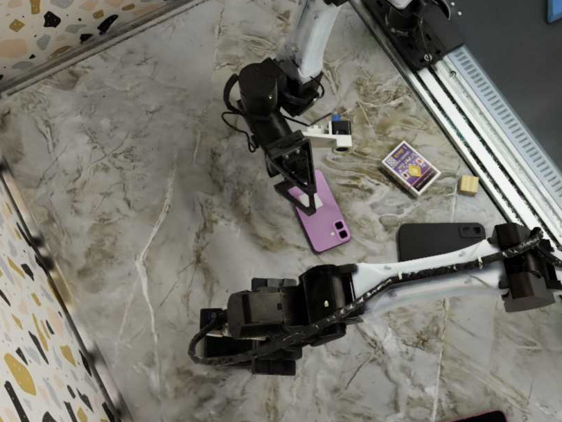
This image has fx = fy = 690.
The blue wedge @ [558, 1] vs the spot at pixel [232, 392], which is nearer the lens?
The spot at pixel [232, 392].

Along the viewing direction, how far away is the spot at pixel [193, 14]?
53.9 in.

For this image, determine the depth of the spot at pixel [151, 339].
45.9 in.

